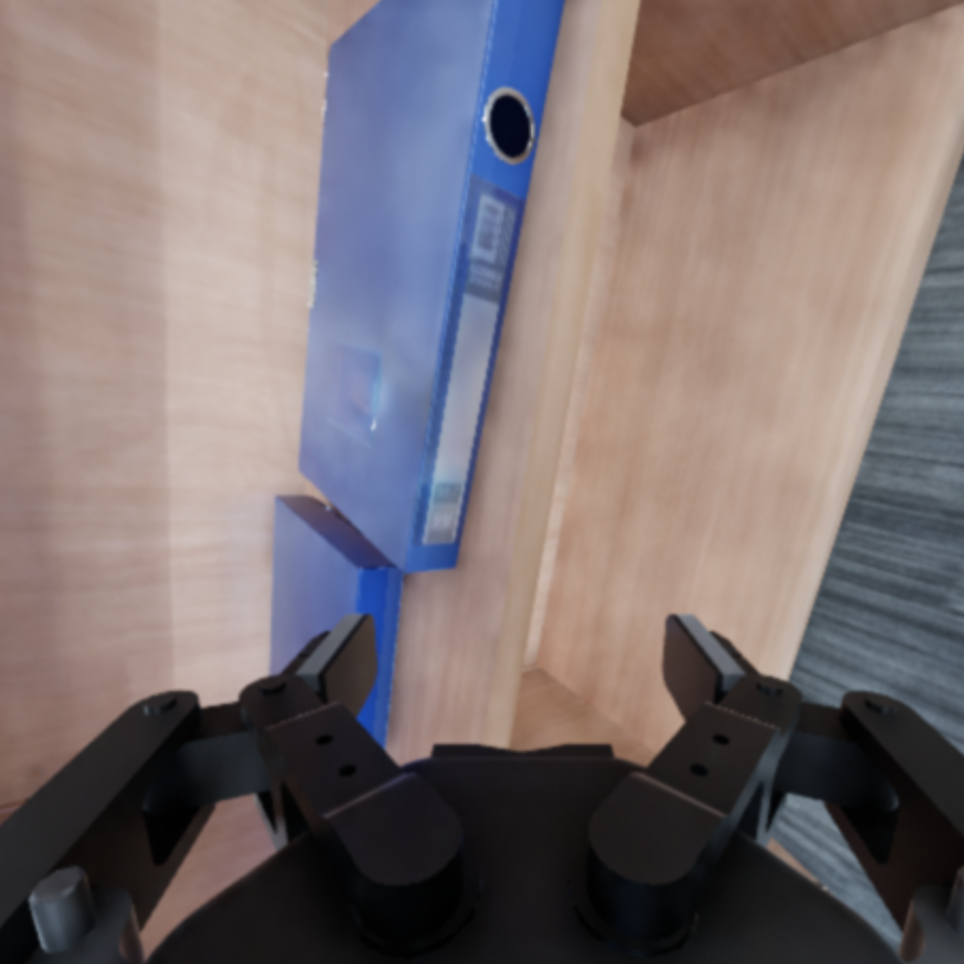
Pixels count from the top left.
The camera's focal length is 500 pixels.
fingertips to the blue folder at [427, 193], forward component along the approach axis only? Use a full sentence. The axial distance from the jaws to the blue folder at [427, 193] is 16.5 cm.
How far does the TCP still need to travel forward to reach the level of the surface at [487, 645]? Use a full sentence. Depth-wise, along the approach, the surface at [487, 645] lies in front of the fingers by 14.5 cm.
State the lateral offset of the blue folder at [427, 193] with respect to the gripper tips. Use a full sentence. The sideways correction needed to align the end effector with the blue folder at [427, 193] is 4.9 cm to the left.
